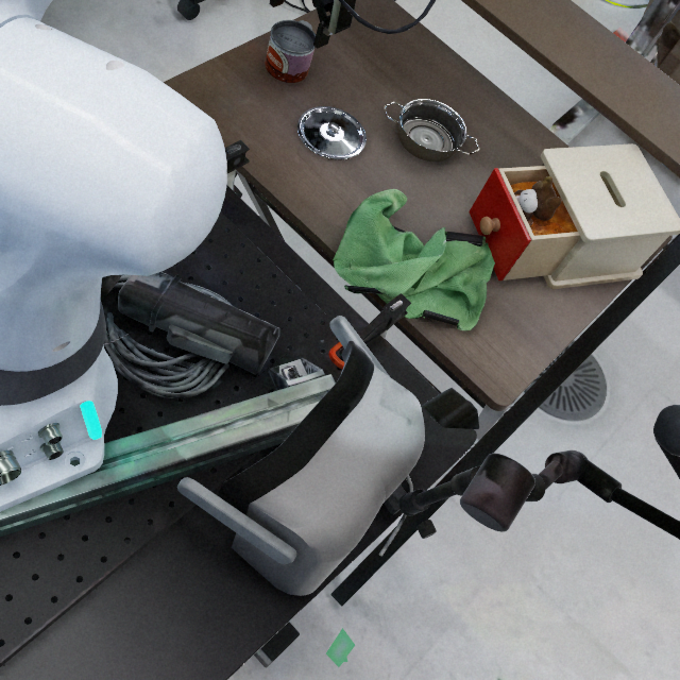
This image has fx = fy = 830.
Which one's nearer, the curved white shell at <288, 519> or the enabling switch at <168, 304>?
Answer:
The curved white shell
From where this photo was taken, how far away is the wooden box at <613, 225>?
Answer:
103.6 centimetres
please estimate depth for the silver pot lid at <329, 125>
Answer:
114.1 centimetres
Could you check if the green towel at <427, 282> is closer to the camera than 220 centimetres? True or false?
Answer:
True
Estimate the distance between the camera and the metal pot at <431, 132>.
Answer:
120.3 centimetres
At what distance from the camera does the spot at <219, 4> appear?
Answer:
228.3 centimetres
